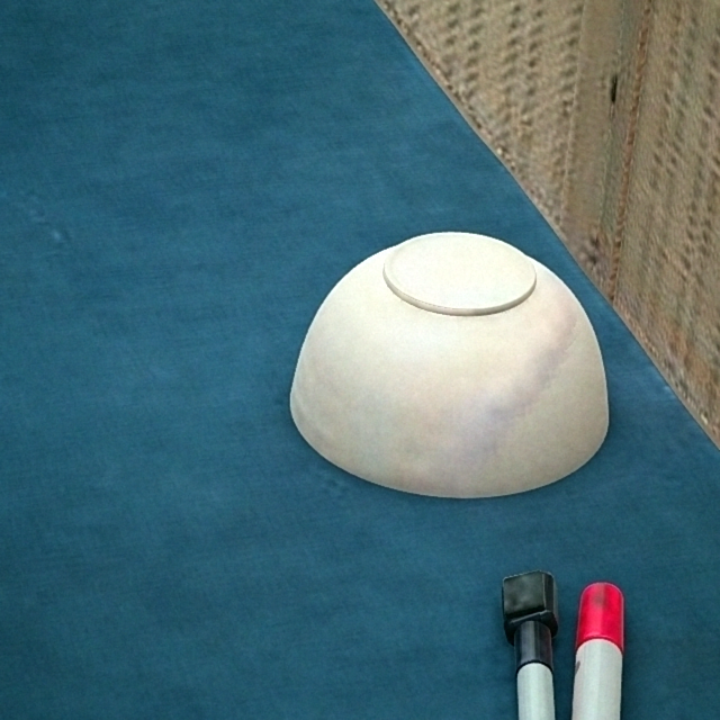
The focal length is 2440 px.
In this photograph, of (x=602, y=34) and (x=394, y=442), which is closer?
(x=394, y=442)

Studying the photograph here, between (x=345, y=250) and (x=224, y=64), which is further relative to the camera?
(x=224, y=64)

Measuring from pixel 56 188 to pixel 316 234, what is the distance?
114 mm

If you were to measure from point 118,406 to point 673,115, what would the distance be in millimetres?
892

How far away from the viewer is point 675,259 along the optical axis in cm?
173.3

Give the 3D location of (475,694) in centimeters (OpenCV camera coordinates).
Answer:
(3.6, 10.4, 76.1)

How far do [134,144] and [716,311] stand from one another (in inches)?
27.94

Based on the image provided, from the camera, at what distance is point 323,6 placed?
1.196 metres

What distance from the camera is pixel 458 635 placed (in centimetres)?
78.6

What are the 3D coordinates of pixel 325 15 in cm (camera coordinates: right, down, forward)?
(-1.7, -16.7, 118.8)

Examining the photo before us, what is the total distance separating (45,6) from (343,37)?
0.146m

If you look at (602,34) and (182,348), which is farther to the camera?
(602,34)

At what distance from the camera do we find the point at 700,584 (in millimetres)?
814

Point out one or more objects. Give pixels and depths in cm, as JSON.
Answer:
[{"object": "white marker", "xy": [595, 700], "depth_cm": 73.9}]

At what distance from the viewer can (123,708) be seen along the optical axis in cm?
74.8

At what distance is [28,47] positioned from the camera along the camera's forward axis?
1.141 meters

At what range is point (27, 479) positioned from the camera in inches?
33.36

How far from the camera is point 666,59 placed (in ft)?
5.590
